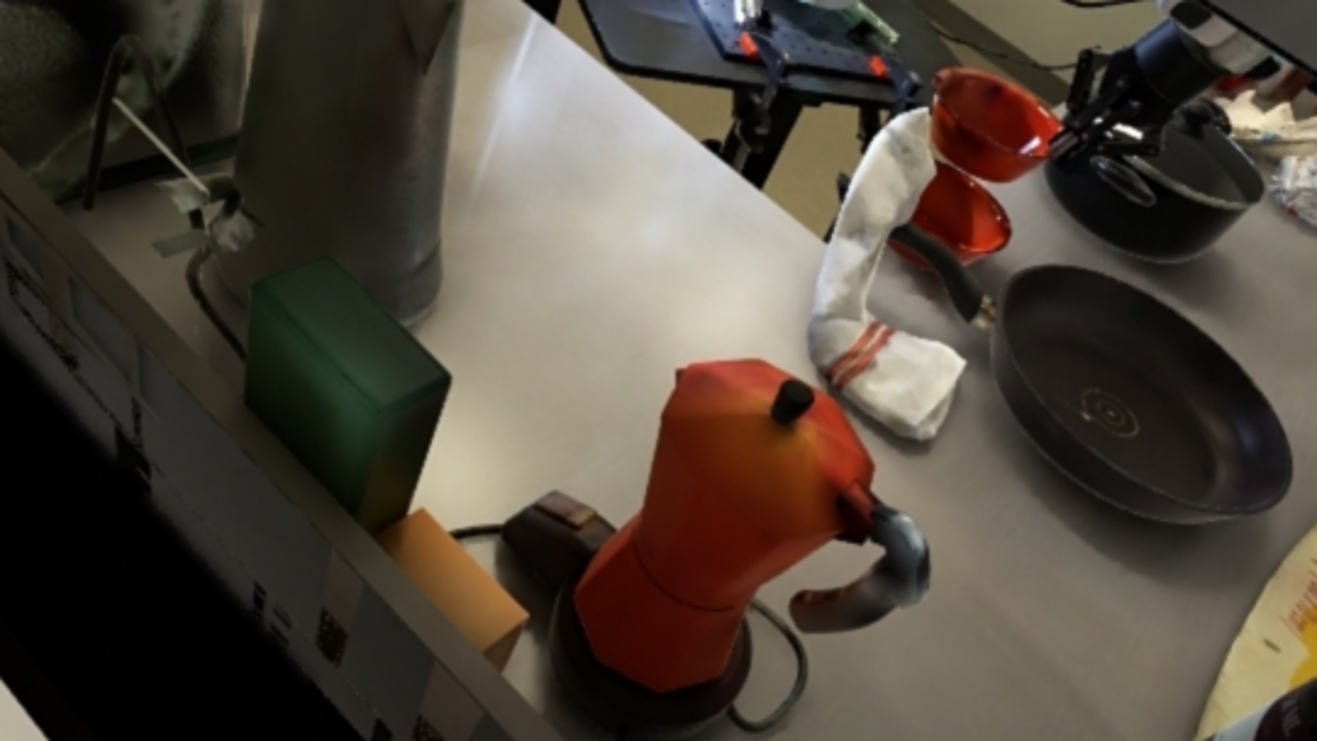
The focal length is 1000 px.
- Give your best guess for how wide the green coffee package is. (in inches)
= 4.8
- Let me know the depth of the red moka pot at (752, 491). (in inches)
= 17.8
